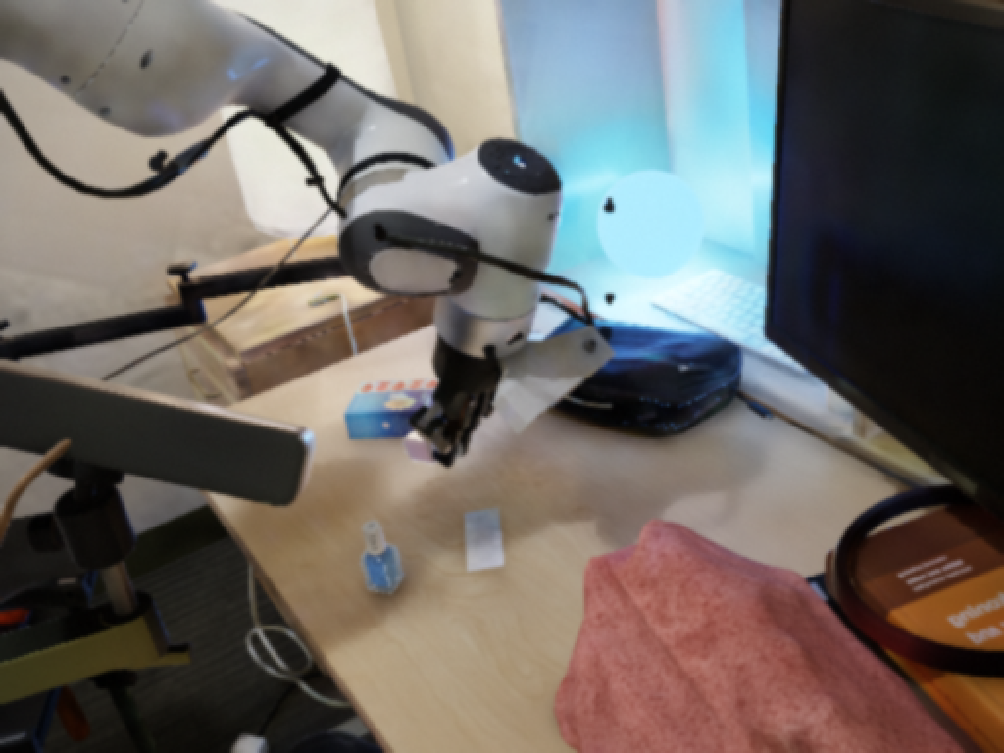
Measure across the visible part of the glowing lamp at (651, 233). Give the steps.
Actual size ≈ 14.0 cm
Edge pixels: (651, 171), (651, 277)
Size in the image = 277 - 171 = 106 px
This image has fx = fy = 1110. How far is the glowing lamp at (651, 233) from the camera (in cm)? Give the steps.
Distance from the camera = focal length × actual size / size in the image = 1110 × 14.0 / 106 = 146.6 cm
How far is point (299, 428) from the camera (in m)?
0.447
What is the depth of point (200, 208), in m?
2.194
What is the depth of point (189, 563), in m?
2.417
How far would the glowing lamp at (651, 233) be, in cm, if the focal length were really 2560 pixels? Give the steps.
Distance from the camera = focal length × actual size / size in the image = 2560 × 14.0 / 106 = 338.1 cm
